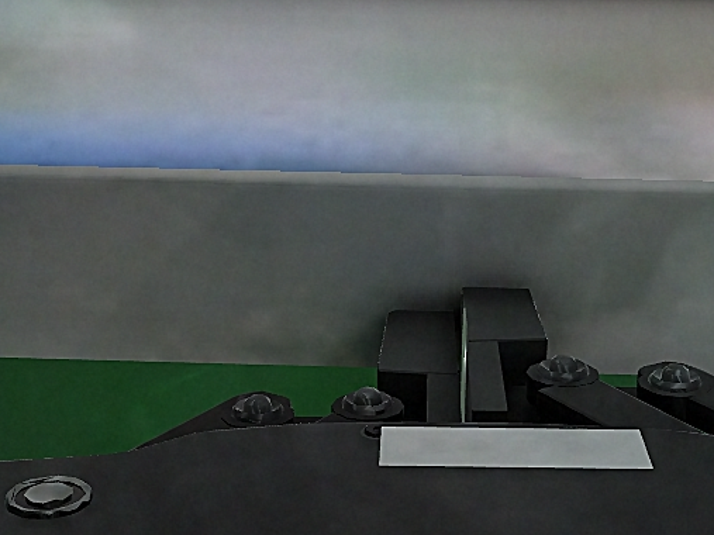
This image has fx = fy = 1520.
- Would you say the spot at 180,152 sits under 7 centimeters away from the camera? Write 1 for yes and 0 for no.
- 0
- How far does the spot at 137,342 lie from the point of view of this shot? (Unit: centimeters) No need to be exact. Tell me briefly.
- 18 centimeters.
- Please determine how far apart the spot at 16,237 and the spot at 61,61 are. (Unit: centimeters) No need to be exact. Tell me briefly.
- Somewhere around 2 centimeters.
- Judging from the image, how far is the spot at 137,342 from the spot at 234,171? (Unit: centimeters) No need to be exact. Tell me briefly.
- ~3 centimeters
